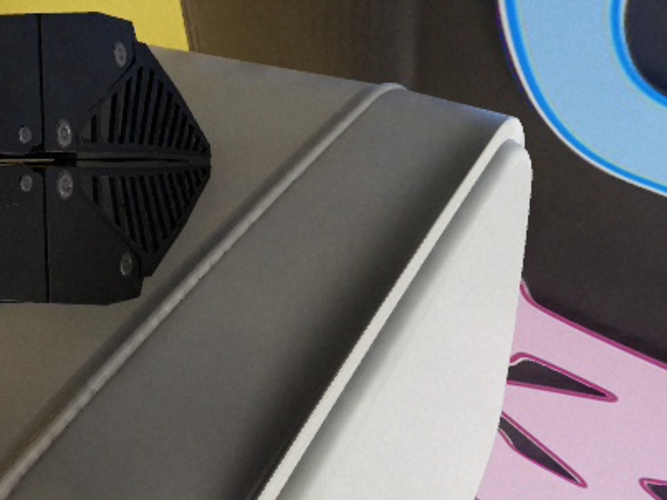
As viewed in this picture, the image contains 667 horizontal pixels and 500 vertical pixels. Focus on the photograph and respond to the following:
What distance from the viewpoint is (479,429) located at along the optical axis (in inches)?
11.98

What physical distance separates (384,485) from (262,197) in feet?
0.260

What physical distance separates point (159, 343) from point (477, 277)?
0.322 feet

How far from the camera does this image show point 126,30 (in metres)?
0.164

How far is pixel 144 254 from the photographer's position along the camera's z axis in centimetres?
17.4

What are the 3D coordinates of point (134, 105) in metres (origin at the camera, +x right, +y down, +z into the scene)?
(-0.043, -0.032, 0.169)

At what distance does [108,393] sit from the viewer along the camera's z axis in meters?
0.159

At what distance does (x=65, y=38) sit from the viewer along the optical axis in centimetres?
14.2

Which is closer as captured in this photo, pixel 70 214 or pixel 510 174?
pixel 70 214

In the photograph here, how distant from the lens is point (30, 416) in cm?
15.7

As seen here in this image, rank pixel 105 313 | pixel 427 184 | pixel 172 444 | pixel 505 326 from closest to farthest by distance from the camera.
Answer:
pixel 172 444
pixel 105 313
pixel 427 184
pixel 505 326

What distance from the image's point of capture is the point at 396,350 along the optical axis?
174mm

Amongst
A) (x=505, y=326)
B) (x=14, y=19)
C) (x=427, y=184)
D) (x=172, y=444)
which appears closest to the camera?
(x=14, y=19)

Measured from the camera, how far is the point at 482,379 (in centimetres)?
27.8

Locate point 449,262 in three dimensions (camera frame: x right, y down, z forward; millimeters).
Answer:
(30, 3, 194)

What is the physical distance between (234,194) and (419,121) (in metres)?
0.061

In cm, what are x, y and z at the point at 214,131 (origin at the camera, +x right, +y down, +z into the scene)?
(-3.5, -3.6, 22.9)

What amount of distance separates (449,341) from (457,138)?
5.9 cm

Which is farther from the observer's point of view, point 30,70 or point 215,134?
point 215,134

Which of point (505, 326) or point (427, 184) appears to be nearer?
point (427, 184)

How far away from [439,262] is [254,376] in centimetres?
5.9

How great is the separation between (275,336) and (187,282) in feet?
0.088

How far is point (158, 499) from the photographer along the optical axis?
141mm
